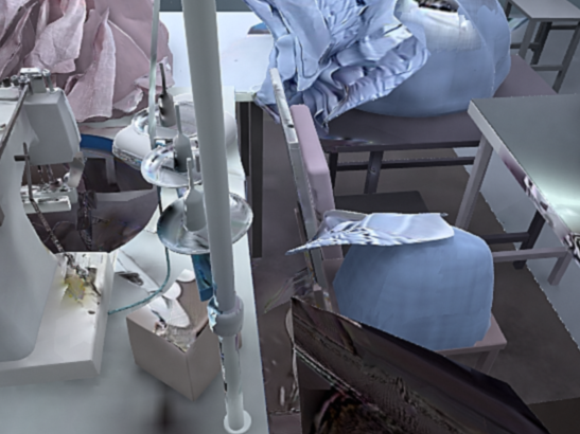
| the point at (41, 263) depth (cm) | 88.3 |
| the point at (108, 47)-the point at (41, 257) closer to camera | point at (41, 257) |
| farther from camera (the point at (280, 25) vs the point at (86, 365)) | point at (280, 25) |
